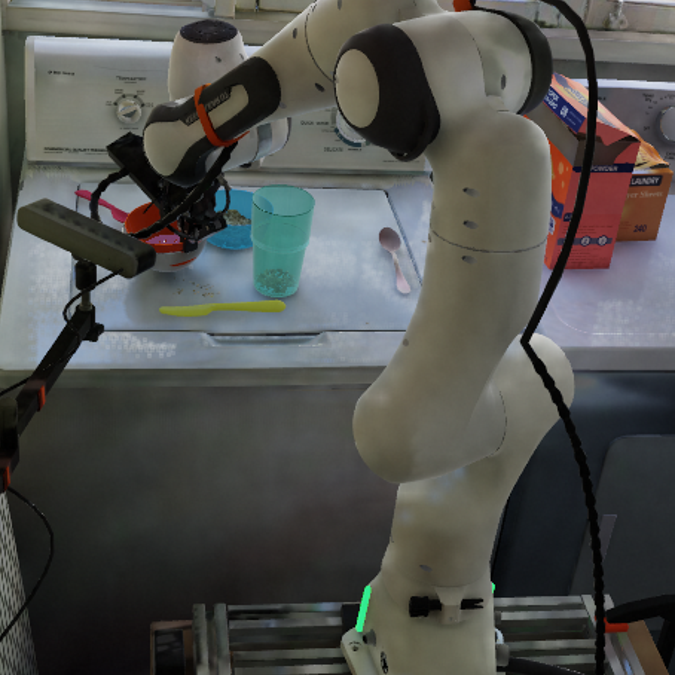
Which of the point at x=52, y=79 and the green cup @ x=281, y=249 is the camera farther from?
The point at x=52, y=79.
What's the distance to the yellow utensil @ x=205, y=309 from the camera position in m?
1.69 metres.
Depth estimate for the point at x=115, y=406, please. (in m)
1.61 metres.
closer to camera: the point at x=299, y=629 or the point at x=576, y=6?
The point at x=299, y=629.
